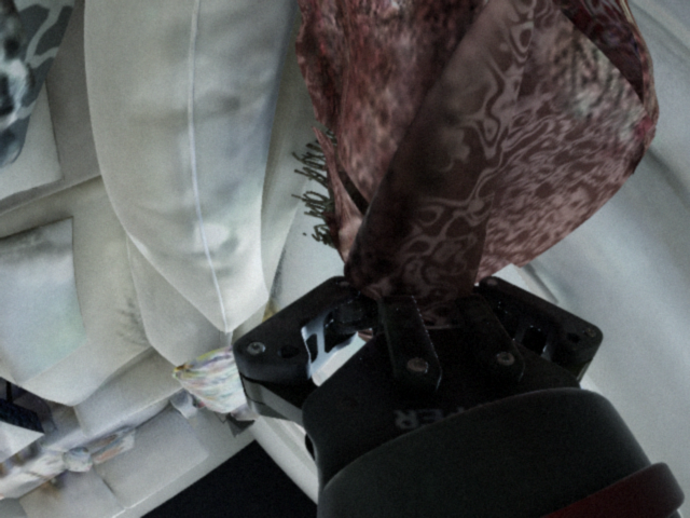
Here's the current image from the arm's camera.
estimated depth of the maroon fabric at pixel (457,154): 6.8 cm.
distance the maroon fabric at pixel (457,154) to the spot at (493,237): 11.1 cm.
closer: the cream back cushion at pixel (180,141) or the spot at (523,227): The spot at (523,227).
lens-to-spot at (371,377) distance: 7.8 cm.
camera range to the spot at (275,151): 43.0 cm.
the spot at (321,344) observed depth: 11.0 cm.
the spot at (163,289) vs the spot at (36,296) nearer camera: The spot at (36,296).
the spot at (36,296) to the cream back cushion at pixel (180,141) straight line: 58.8 cm.
